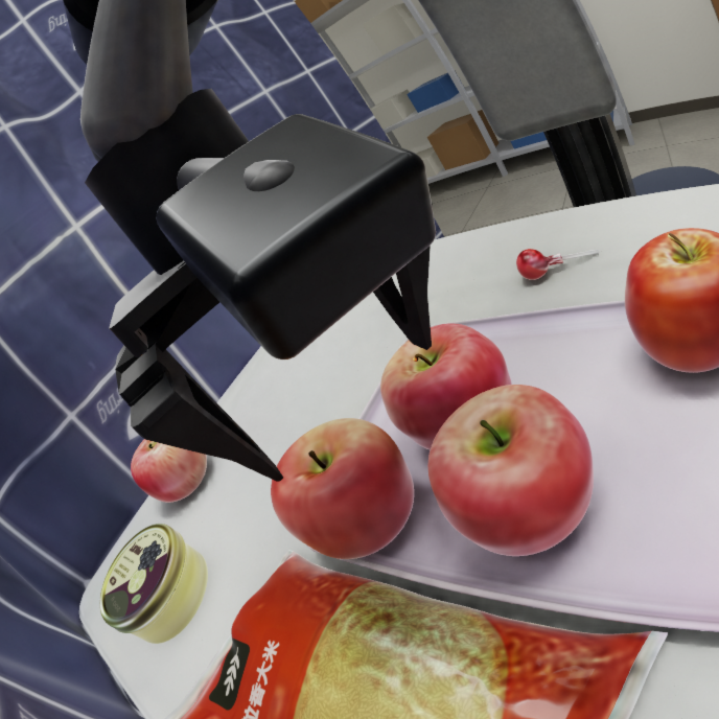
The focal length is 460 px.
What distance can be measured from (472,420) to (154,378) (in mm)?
139

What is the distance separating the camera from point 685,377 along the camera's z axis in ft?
0.73

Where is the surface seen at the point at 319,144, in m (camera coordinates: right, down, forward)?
(-0.007, -0.042, 0.081)

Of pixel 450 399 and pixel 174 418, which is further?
pixel 450 399

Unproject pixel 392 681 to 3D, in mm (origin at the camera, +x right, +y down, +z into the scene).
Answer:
(14, 130, 152)

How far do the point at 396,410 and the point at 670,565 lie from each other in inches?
6.77

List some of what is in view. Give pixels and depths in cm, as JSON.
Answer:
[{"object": "red apple", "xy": [530, 456], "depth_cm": 17.1}]

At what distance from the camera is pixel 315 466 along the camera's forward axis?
251 millimetres

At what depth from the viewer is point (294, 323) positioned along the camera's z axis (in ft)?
0.25

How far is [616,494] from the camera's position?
0.20 m

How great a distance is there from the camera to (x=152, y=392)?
0.15m

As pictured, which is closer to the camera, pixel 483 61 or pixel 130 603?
pixel 130 603

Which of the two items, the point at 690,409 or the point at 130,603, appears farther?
the point at 130,603

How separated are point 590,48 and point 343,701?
2.003ft

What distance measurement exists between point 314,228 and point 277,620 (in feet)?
0.71

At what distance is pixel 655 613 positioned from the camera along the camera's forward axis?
0.458 ft

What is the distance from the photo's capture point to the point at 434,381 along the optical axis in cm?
24.9

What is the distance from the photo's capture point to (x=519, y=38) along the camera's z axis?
1.347ft
